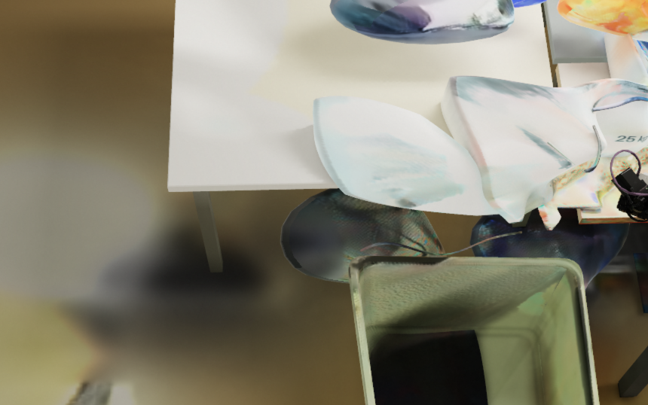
between the large white sack at x=557, y=131 and the off-white bin at x=519, y=375 which is further from camera That's the off-white bin.
camera to the plastic bag at x=348, y=147 distance pls
A rough figure will do. Approximately 3.3 m.
Measure the plastic bag at x=348, y=147 to the off-white bin at x=519, y=375, straight line. A rough figure will do. I'd say 1.1 m.
From where this photo was taken, how far away is pixel x=400, y=186? A rough figure will do. 3.3 m from the camera.
How far is pixel x=554, y=179 from where the picture was taken? A rough figure will do. It's roughly 3.3 m from the lens.
What is the Euclidean distance between pixel x=600, y=165 and the large white sack at x=557, y=131? A rough figure will do. Straight line: 0.3 m.
Give the 3D distance separating pixel x=554, y=179 and pixel x=503, y=174. A rough figure will do. About 0.2 m apart.
Is pixel x=476, y=348 further away from the camera than pixel x=524, y=122? Yes.
